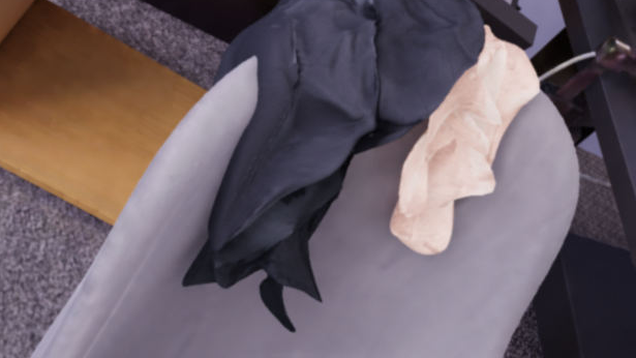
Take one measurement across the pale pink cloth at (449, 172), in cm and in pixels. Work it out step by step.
Physical span ~ 18.8 cm
Opposite edges: (408, 246), (521, 49)
Apparent span = sqrt((521 - 408)**2 + (246 - 49)**2) = 227 px
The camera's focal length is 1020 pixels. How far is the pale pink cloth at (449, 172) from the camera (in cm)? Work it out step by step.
Depth = focal length * physical span / apparent span = 1020 * 18.8 / 227 = 84.5 cm
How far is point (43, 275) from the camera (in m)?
1.40
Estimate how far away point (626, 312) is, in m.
1.75
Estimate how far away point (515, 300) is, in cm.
93.5
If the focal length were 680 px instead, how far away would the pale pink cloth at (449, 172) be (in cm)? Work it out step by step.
Depth = focal length * physical span / apparent span = 680 * 18.8 / 227 = 56.3 cm
